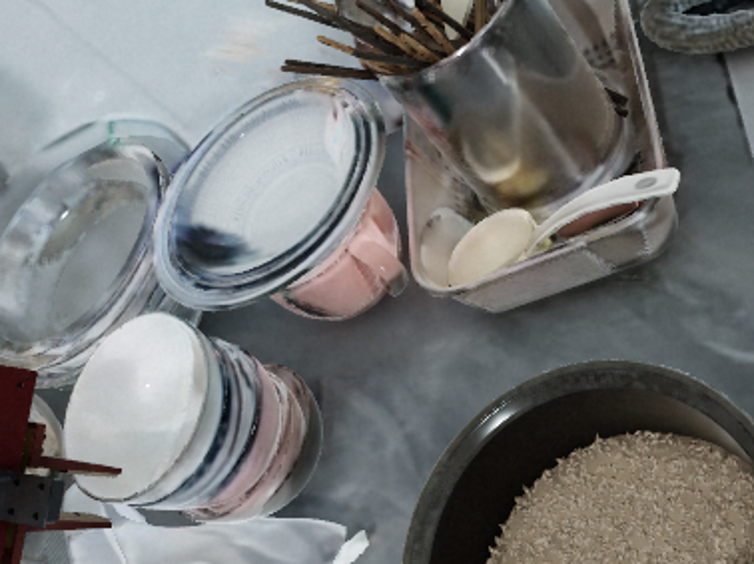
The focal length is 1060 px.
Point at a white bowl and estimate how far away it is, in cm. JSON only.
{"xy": [172, 389], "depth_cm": 75.6}
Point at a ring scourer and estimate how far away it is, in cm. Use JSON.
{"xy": [725, 30], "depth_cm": 73.3}
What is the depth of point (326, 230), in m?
0.721
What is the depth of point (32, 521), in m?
0.583
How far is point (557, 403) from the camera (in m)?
0.578
